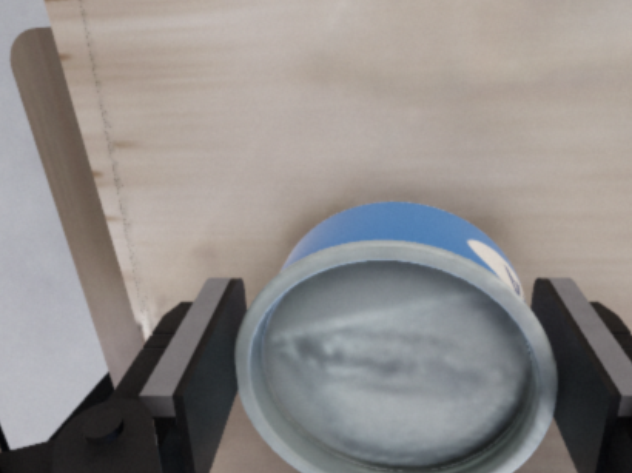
Between pixel (94,398) and pixel (489,442), which is at greater depth? Pixel (94,398).
What distance separates pixel (564,338) from the camera? 9.2 cm.
Check: pixel (404,344) nearer than 5 cm to camera? Nope.
How much distance separates the camera from pixel (137,376)? 9.3 cm.
What's the z-distance of pixel (332,228) from the camera? 11.1 cm.
Estimate the distance between the camera and pixel (455,345). 10.5 cm.
